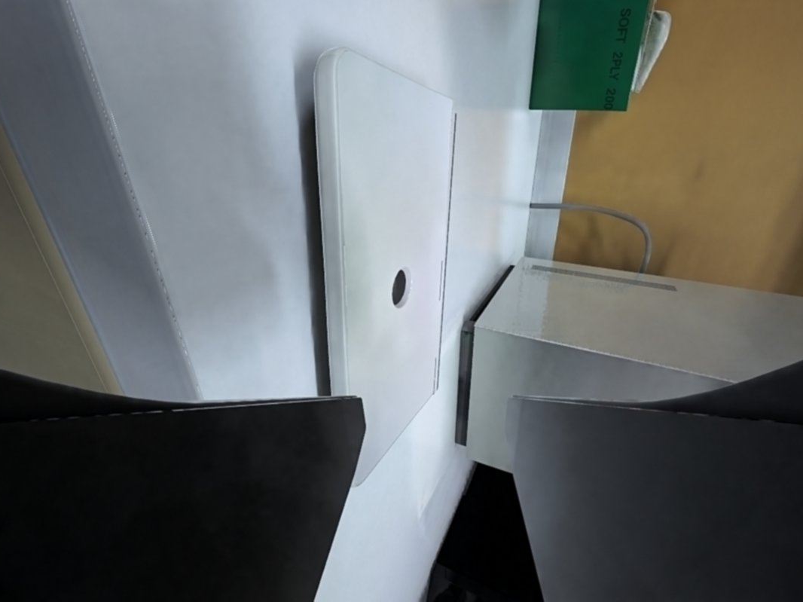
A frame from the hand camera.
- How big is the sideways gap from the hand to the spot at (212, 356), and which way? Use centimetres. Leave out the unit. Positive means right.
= -7.0
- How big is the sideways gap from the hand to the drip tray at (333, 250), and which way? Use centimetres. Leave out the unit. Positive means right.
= -3.7
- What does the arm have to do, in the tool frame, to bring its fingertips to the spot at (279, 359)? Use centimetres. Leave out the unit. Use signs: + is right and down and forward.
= (-6.2, 1.4, 4.1)
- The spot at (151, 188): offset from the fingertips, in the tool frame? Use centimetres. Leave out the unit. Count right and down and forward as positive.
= (-7.0, -5.4, 2.0)
